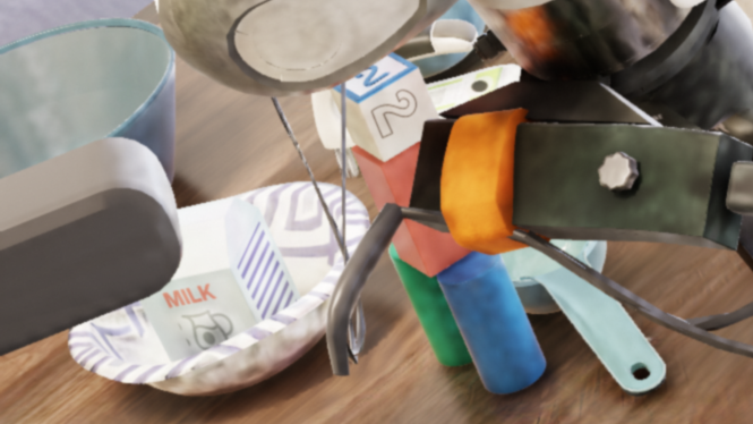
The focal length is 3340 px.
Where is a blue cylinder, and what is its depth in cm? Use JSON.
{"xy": [512, 365], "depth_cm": 144.1}
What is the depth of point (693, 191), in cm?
119.4
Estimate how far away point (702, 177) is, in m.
1.193
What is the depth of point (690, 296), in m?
1.465
